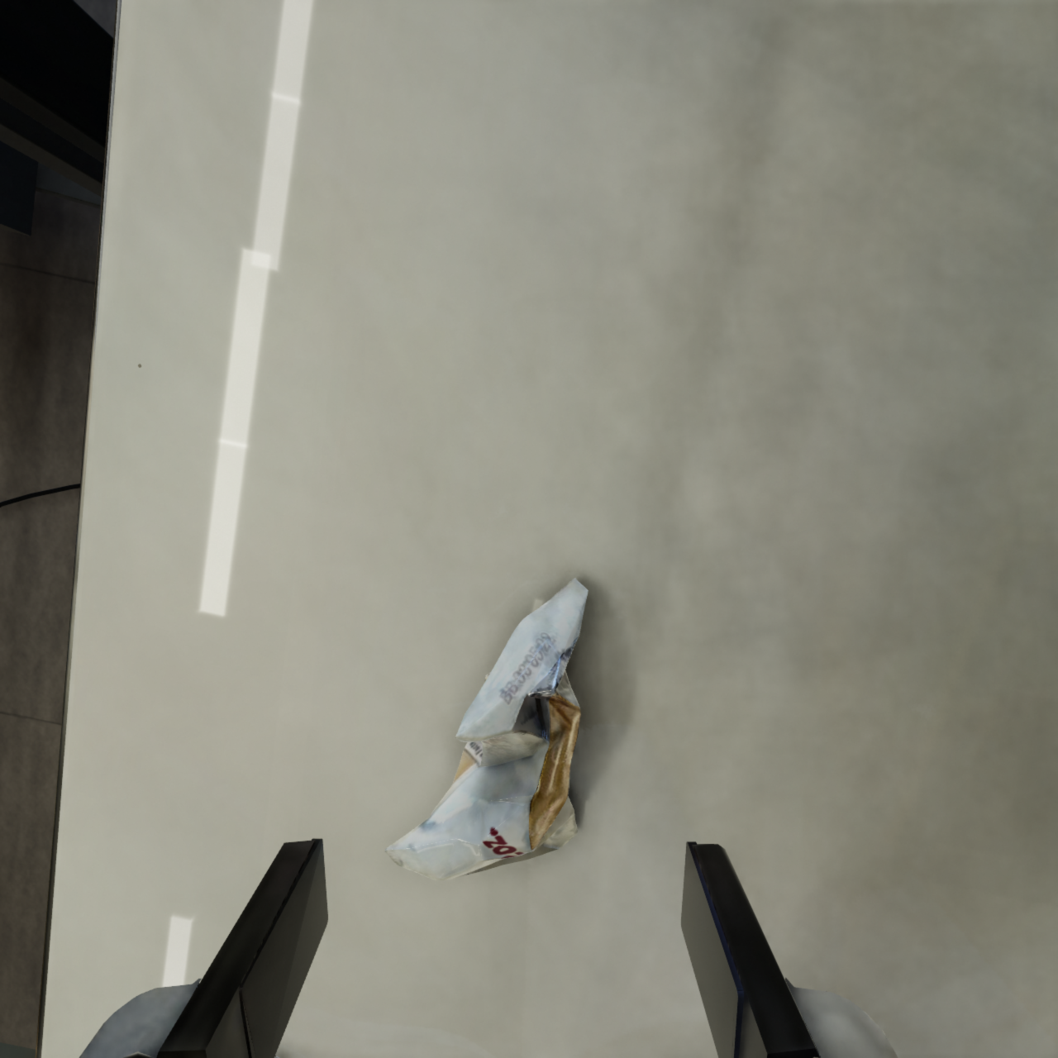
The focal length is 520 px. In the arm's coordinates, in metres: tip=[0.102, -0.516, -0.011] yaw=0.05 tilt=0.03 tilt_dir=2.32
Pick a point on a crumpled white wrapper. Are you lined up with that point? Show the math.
Crumpled white wrapper: at (491, 812)
Where the gripper would land: (510, 746)
Error right in the image ≈ -0.006 m
Error up in the image ≈ -0.014 m
Image right, in the arm's axes = (cos(yaw), sin(yaw)) = (cos(0.05), sin(0.05)) = (0.999, 0.050)
Image up, in the arm's axes = (-sin(yaw), cos(yaw)) = (-0.050, 0.999)
Move = error right × image right + error up × image up = -0.006 × (0.999, 0.050) + (-0.014) × (-0.050, 0.999) = (-0.005, -0.014) m
Goal = tip + move = (0.102, -0.516) + (-0.005, -0.014) = (0.097, -0.530) m
Length of the move = √((-0.005)² + (-0.014)²) = 0.015 m
Lined up (within 0.02 m)? 0.015 < 0.02, so yes
